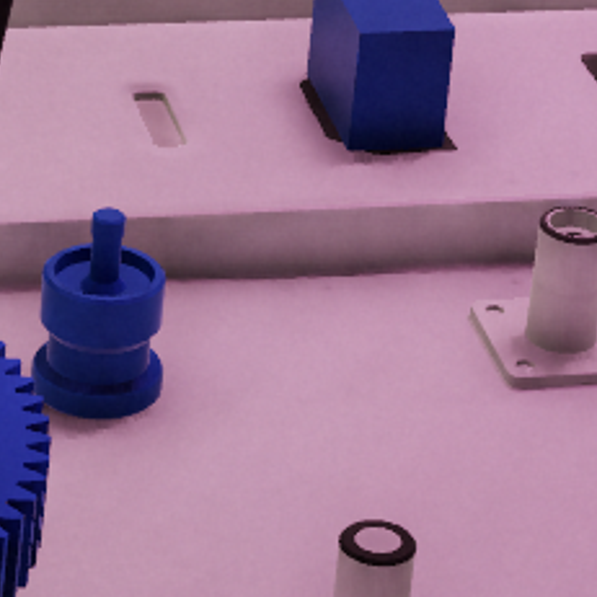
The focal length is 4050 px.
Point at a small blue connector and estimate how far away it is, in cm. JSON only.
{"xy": [107, 288], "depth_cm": 44.7}
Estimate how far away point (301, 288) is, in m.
0.48
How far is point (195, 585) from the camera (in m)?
0.42
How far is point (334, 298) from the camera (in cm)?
47.7
